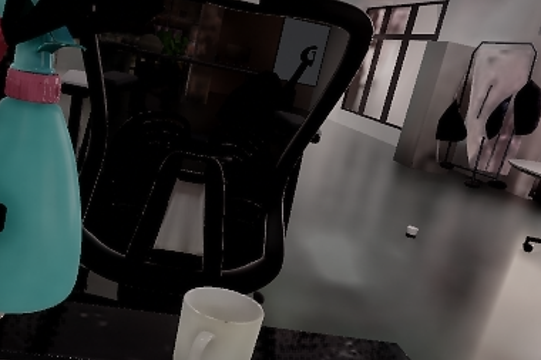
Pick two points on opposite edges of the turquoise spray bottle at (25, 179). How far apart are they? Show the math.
True size ≈ 12.6 cm
Opposite edges: (5, 312), (37, 102)
Apparent size = √((37 − 5)² + (312 − 102)²) = 212 px
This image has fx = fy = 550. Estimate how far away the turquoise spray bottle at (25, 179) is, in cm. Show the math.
Distance = focal length × true size / apparent size = 550 × 12.6 / 212 = 32.7 cm
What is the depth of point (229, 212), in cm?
116.1
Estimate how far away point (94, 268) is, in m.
1.108
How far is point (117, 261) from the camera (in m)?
1.091
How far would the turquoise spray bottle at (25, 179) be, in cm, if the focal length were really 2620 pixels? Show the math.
Distance = focal length × true size / apparent size = 2620 × 12.6 / 212 = 155.7 cm
